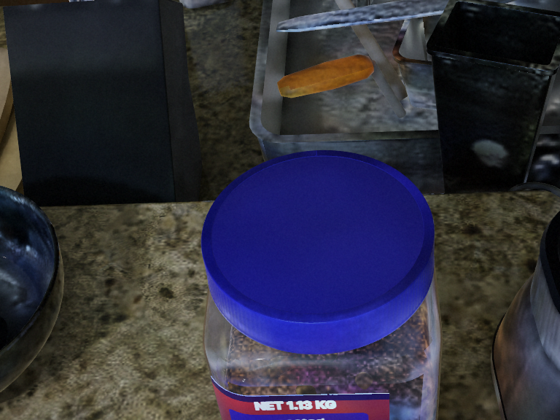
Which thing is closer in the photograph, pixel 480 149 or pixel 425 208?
pixel 425 208

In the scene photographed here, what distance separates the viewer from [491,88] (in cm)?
64.4

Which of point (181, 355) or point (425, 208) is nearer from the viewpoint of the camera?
point (425, 208)

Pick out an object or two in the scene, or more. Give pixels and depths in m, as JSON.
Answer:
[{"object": "cutlery holder", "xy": [499, 133], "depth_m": 0.674}]

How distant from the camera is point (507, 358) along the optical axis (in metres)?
0.54

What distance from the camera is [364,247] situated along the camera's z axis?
0.43m

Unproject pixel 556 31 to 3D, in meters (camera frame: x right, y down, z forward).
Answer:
(0.203, -0.131, 0.658)

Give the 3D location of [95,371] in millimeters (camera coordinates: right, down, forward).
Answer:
(-123, 108, 602)

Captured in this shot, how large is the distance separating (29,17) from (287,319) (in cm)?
44.4

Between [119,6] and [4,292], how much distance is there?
24.9 centimetres

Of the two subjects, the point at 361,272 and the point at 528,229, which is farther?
the point at 528,229

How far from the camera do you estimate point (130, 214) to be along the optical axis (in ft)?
2.30

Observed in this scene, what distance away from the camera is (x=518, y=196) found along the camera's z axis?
0.68 meters

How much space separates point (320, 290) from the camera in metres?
0.41

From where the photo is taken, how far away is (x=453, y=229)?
66.0cm

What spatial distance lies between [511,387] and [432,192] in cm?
33.1

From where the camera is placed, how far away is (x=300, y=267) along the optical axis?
0.42m

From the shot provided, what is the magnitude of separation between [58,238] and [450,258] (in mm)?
296
